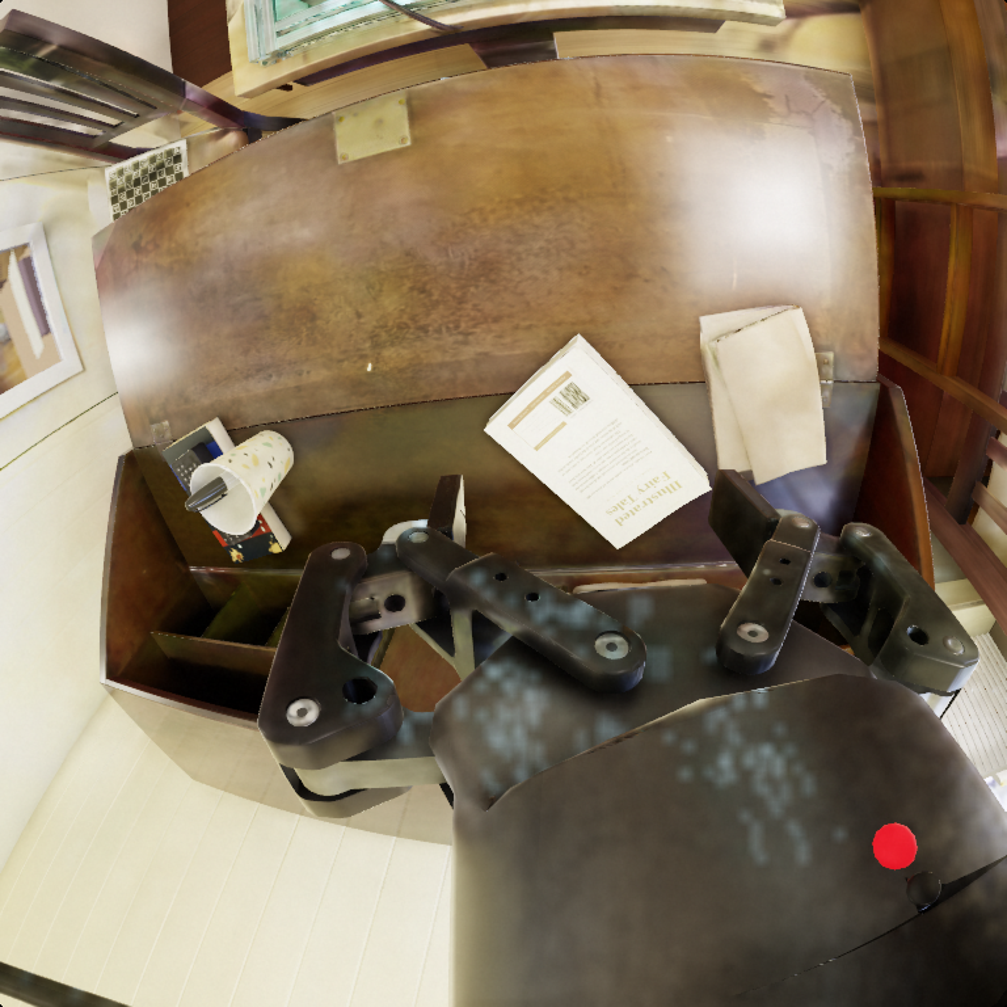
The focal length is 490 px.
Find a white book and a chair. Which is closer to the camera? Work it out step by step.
White book: at (564, 447), depth ≈ 46.9 cm
Chair: at (150, 85), depth ≈ 38.8 cm
Depths: 38.8 < 46.9
Closer: chair
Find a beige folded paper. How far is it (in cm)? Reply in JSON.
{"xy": [770, 397], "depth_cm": 42.5}
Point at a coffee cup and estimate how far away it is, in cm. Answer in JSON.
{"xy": [272, 466], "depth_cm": 49.3}
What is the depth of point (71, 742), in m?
0.698
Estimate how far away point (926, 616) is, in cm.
7.6
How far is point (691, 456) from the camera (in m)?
0.475
